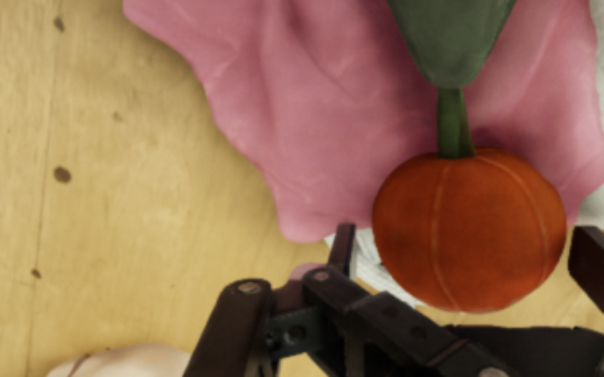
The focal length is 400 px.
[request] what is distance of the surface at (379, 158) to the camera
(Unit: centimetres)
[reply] Roughly 17.2 cm
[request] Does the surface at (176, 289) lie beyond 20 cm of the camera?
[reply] Yes
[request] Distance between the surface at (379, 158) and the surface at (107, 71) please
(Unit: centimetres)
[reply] Roughly 14.3 cm
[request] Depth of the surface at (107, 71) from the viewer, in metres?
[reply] Roughly 0.223 m
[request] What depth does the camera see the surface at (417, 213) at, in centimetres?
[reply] Roughly 14.5 cm
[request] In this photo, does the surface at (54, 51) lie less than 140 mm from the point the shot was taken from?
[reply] No
